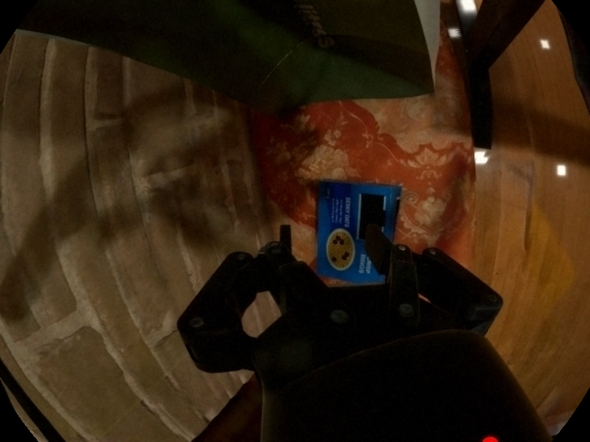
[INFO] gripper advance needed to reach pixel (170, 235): 13.3 centimetres
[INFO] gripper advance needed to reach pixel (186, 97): 23.8 centimetres
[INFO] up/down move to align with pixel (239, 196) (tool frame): 5.3 centimetres down
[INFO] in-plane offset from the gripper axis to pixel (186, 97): 20.7 centimetres left; 14.7 centimetres up
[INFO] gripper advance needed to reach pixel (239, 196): 28.9 centimetres
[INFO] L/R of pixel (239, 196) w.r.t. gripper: left
